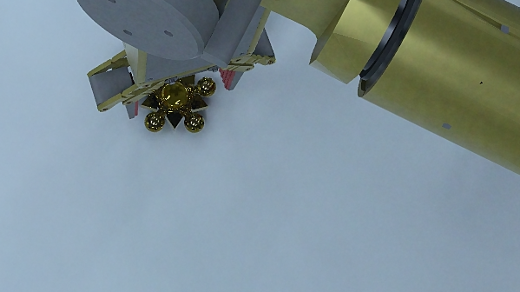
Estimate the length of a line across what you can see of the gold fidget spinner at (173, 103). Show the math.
Physical size ≈ 5.6 cm
Opposite edges: (142, 103), (205, 103)
Size in the image = 205 - 142 = 63 px
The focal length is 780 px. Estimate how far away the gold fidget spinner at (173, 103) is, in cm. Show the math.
Depth = focal length × physical size / size in the image = 780 × 5.6 / 63 = 69.3 cm
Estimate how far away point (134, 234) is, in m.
0.667
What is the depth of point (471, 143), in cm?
33.8
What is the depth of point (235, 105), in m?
0.710
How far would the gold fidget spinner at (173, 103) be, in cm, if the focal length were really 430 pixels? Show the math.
Depth = focal length × physical size / size in the image = 430 × 5.6 / 63 = 38.2 cm
